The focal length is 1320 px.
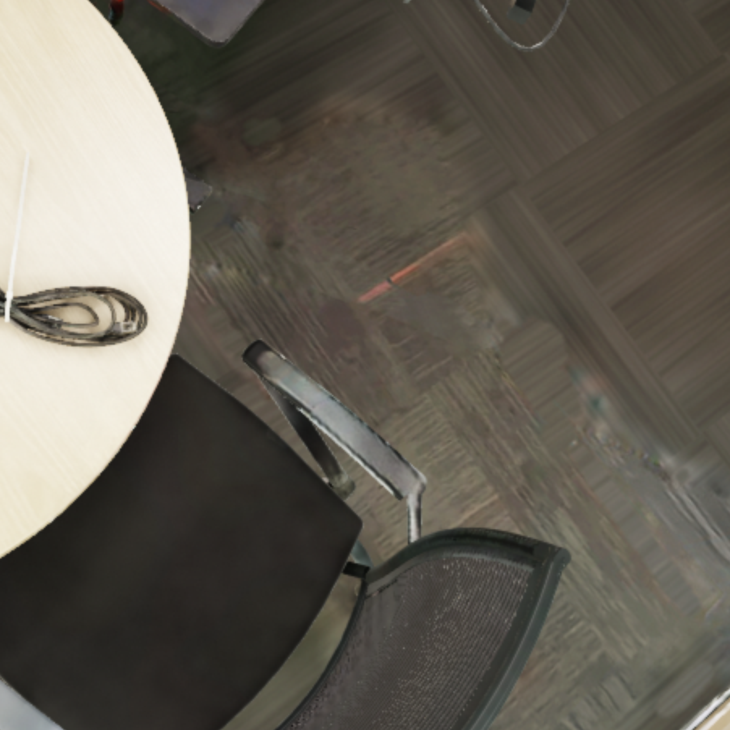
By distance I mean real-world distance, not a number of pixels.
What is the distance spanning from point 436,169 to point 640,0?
0.653m

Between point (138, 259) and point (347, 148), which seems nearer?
point (138, 259)

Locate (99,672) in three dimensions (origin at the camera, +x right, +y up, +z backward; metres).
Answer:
(-0.338, -0.391, -1.696)

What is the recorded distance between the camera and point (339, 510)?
1.830m

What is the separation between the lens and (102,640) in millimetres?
1709

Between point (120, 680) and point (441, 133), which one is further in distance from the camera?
point (441, 133)

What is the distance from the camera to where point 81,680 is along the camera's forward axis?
168.7 centimetres

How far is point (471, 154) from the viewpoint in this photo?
103.33 inches

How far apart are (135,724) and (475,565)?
0.502 m

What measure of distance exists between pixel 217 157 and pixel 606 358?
0.849m

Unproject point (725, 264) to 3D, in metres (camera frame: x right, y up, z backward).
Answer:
(0.747, 0.208, -2.708)

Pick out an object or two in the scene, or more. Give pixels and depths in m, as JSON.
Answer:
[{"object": "chair", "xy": [178, 533], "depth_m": 1.770}]

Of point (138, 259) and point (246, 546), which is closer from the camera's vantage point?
point (138, 259)

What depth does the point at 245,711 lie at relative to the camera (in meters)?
2.239

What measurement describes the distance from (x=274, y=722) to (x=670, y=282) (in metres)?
1.170

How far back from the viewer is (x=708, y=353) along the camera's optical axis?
2.643m

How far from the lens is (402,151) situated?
2.587 metres

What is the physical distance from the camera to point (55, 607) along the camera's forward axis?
5.586 feet
